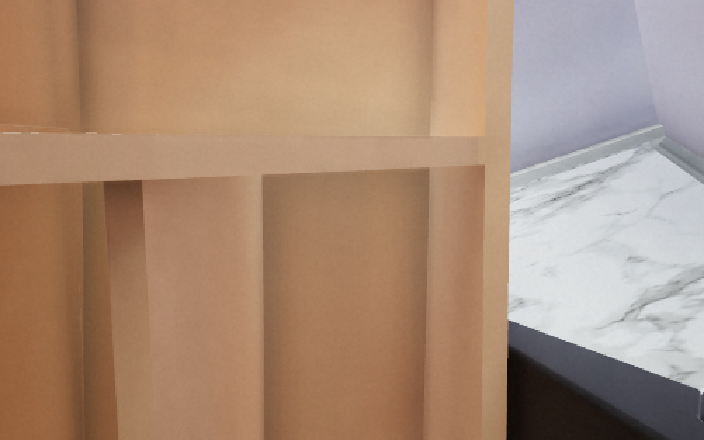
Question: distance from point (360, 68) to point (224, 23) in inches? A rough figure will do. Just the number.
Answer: 1

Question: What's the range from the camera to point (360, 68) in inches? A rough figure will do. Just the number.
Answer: 4

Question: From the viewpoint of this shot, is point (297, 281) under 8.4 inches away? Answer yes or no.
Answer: Yes.

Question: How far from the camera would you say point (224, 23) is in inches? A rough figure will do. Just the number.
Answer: 4

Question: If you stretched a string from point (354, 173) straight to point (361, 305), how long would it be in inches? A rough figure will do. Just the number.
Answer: 1

